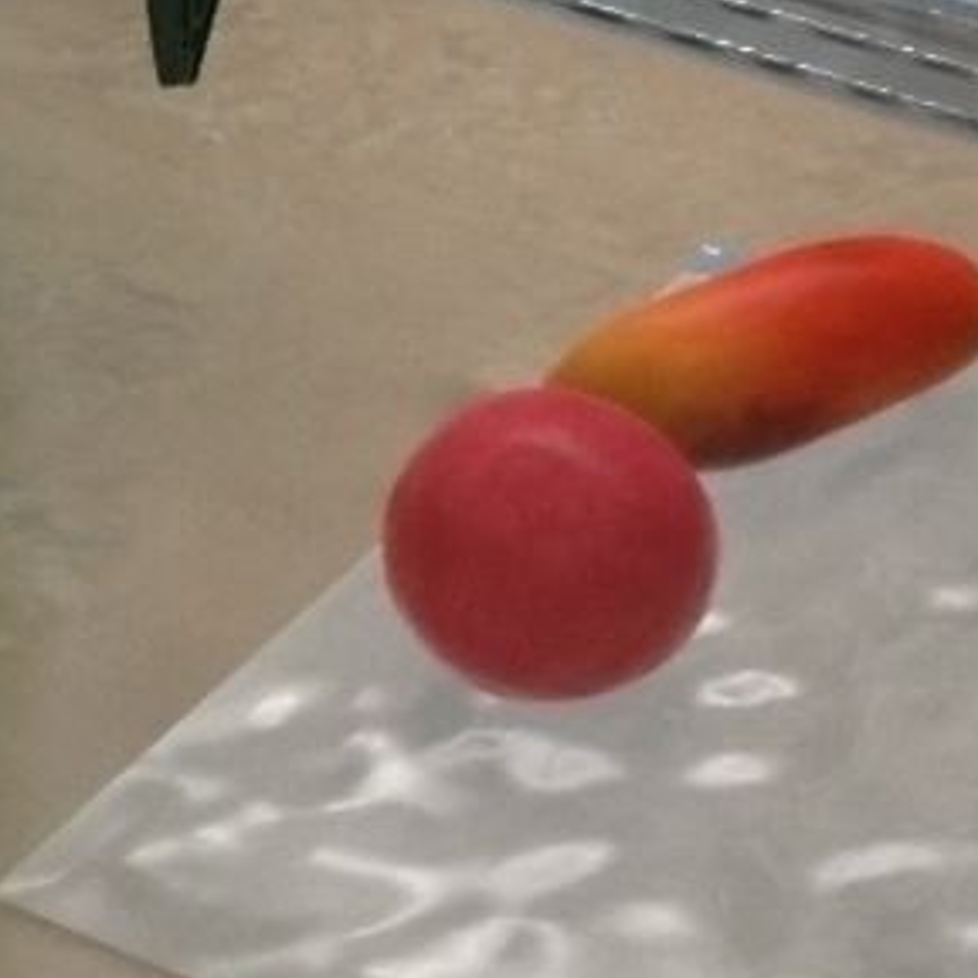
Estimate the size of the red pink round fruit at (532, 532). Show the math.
Actual span ≈ 7.2 cm
Endpoints: (431, 431), (665, 665)
Span in pixels = √((665 - 431)² + (665 - 431)²) = 331 px
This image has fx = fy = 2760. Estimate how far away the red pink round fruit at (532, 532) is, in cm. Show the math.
Distance = focal length · actual span / span in pixels = 2760 · 7.2 / 331 = 60.0 cm
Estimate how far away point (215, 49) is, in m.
0.946
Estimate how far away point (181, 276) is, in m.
0.808
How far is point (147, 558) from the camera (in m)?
0.684
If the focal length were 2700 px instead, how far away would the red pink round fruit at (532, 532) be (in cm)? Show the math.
Distance = focal length · actual span / span in pixels = 2700 · 7.2 / 331 = 58.7 cm
